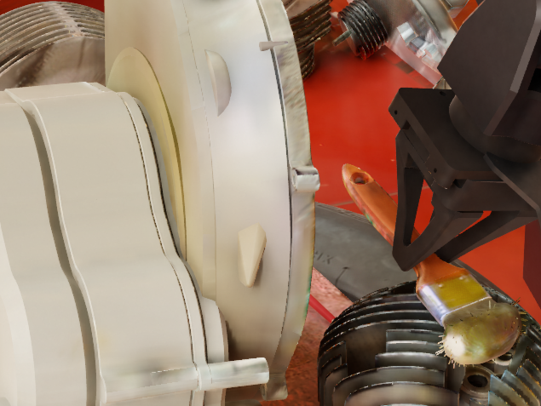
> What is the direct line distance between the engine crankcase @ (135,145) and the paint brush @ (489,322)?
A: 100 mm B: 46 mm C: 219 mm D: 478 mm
C
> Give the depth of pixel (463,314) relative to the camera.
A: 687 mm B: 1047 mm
B
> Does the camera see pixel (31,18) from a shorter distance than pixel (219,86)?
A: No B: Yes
A
